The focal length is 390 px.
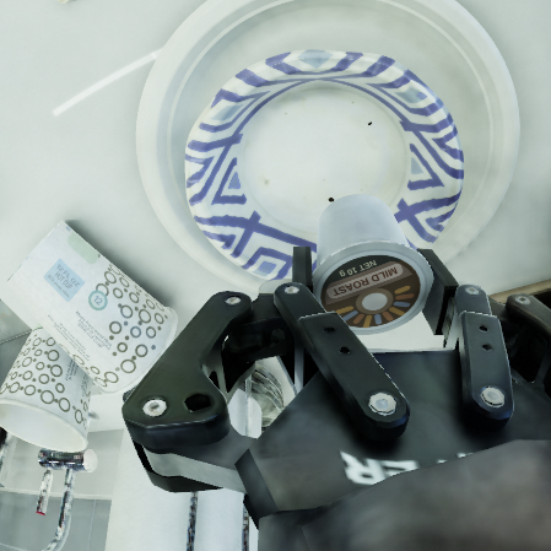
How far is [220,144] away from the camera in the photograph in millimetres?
196

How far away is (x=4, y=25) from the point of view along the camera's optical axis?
0.157 meters

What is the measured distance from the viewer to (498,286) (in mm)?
302

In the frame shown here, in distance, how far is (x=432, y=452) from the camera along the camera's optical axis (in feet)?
0.220

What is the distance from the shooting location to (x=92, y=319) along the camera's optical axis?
237 mm

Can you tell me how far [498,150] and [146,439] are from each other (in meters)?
0.230

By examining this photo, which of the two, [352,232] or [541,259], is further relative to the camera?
[541,259]

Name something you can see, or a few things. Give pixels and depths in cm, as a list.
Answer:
- white patterned paper cup [73,313]: 23.0 cm
- coffee pod [378,257]: 13.4 cm

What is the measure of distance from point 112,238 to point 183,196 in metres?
0.080

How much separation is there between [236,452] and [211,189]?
15.9 centimetres

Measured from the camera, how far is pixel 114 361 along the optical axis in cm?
24.8

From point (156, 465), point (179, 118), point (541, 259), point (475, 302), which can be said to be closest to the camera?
point (156, 465)

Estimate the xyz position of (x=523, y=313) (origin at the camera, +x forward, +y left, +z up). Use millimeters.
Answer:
(110, -82, -11)

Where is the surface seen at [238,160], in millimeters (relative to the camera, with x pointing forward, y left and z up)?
(222, 22, 68)

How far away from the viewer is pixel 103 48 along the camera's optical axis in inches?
7.02

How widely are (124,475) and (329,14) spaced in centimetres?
34.2

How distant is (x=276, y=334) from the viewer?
0.128m

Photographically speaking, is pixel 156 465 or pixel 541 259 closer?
pixel 156 465
